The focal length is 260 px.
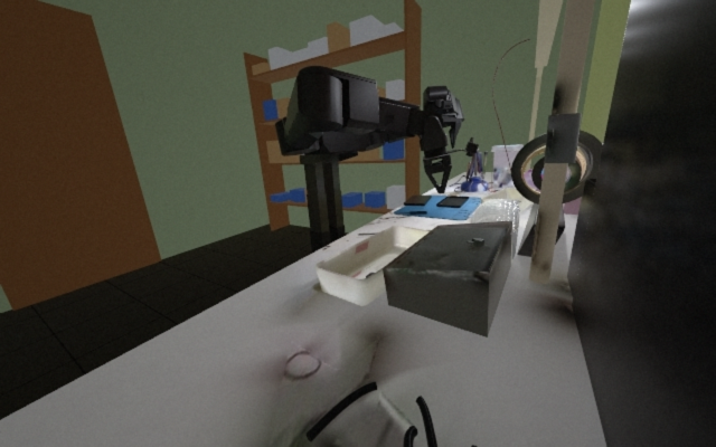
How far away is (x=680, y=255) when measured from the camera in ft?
0.375

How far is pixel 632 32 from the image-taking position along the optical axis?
20.8 cm

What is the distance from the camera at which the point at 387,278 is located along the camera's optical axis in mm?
321

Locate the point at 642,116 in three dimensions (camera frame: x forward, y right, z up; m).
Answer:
(0.170, 0.184, 0.069)

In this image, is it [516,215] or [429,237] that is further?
[516,215]

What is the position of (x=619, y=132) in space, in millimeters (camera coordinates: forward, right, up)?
(212, 210, 73)

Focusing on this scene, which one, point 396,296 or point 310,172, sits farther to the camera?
point 310,172

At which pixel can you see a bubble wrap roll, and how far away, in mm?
(502, 211), 503 mm

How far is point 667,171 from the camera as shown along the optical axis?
0.133 metres

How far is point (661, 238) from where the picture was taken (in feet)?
0.429

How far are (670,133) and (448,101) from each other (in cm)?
71.8

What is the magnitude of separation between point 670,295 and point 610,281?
0.288 feet

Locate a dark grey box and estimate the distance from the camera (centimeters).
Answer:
(427,274), 28.8 centimeters

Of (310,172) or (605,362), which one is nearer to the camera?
(605,362)

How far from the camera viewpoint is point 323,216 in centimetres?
113.4

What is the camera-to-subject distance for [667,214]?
0.129m

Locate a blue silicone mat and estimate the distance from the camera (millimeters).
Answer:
(462,212), 731 millimeters

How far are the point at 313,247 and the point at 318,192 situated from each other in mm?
261

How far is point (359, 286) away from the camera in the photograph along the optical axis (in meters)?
0.319
